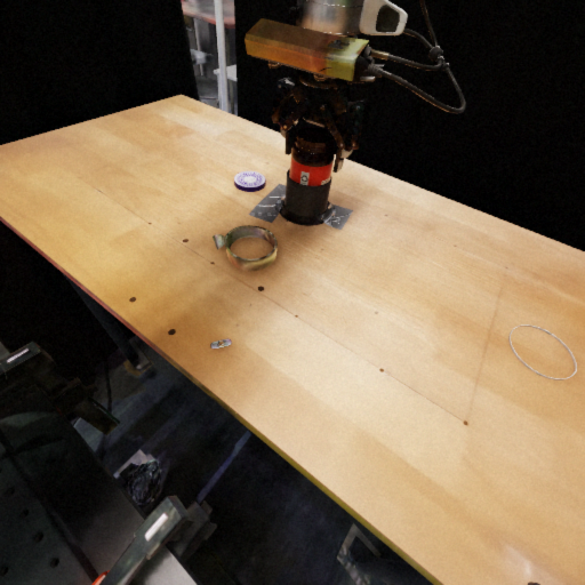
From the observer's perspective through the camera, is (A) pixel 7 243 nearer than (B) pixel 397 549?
No

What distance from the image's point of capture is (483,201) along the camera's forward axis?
0.82 m

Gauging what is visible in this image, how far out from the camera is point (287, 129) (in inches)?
18.48

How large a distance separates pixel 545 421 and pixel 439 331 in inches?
5.66

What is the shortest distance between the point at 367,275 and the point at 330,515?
0.90m

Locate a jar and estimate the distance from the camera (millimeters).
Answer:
(318, 154), 455 millimeters

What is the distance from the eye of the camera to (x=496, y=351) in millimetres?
390

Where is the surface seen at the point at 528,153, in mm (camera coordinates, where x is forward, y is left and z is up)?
(703, -563, 331)

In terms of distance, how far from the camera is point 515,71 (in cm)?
64.2

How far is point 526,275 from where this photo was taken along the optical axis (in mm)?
489

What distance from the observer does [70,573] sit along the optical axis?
0.760ft

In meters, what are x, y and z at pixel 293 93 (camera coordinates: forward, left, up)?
(0.431, -0.001, 0.292)

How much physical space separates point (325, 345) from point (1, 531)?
33.7 cm

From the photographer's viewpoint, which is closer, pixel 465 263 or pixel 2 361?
pixel 2 361

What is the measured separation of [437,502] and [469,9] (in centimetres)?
93.9

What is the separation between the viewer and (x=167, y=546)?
0.26 meters

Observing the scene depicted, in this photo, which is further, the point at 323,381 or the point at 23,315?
the point at 23,315

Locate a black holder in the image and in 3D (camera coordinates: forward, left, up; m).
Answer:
[310, 206], at (0.516, -0.031, 0.151)

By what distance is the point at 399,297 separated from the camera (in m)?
0.44
